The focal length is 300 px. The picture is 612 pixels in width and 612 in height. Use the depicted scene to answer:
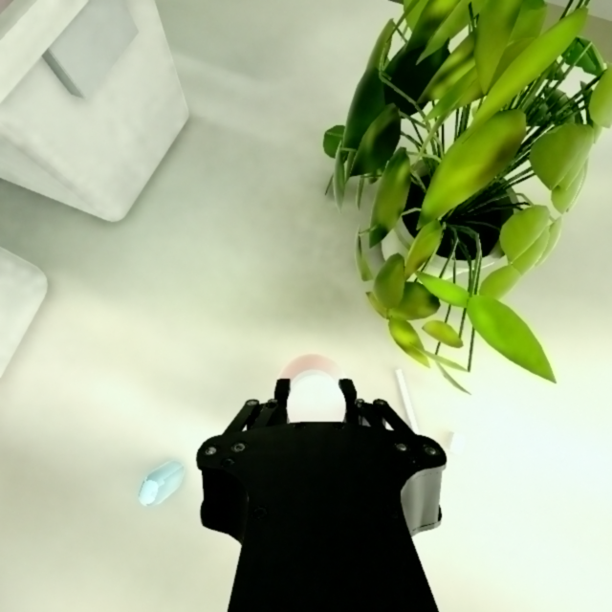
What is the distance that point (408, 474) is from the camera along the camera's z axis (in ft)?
0.31

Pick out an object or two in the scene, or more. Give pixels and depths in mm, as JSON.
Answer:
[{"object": "green potted plant", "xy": [439, 201], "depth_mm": 230}, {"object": "small light blue block", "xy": [153, 490], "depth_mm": 304}, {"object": "thin white rod", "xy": [401, 383], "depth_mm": 388}]

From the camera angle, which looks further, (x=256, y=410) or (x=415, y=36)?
(x=415, y=36)

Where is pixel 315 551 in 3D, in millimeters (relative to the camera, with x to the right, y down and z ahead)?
(2, 59, 71)

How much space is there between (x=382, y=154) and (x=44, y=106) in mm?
322

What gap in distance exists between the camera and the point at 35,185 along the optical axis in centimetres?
40.5

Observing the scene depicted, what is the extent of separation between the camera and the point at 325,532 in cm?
7.6

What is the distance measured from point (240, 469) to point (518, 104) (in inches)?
13.16

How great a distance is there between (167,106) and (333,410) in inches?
19.71

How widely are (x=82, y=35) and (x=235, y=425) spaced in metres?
0.38

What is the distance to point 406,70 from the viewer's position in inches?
11.18

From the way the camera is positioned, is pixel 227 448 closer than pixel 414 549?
No

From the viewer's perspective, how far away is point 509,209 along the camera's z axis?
34.4 centimetres

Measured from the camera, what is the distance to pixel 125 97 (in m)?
0.36

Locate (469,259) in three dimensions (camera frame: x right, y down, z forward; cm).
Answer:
(15.2, -4.3, 27.4)

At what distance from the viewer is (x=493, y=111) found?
18.0 centimetres

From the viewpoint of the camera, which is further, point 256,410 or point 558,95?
point 558,95

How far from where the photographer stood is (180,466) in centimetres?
35.6
